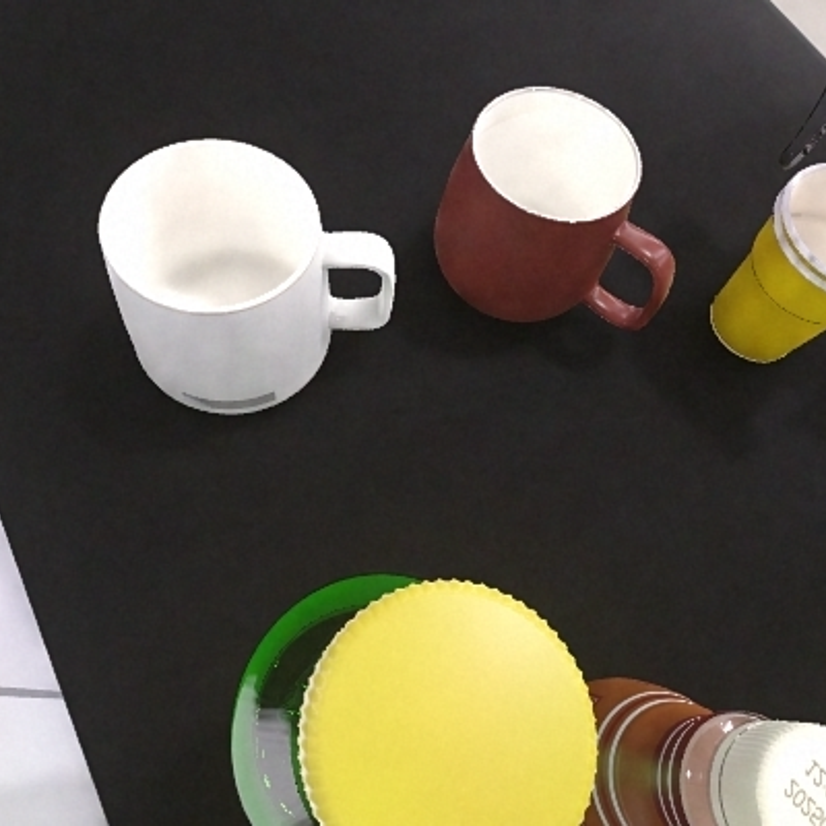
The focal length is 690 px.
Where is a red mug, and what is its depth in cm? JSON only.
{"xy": [500, 203], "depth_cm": 30.1}
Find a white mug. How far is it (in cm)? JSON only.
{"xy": [191, 226], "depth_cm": 33.0}
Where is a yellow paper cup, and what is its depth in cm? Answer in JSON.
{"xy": [796, 306], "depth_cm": 33.2}
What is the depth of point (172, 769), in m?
0.27
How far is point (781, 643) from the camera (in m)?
0.33
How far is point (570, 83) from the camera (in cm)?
45.8
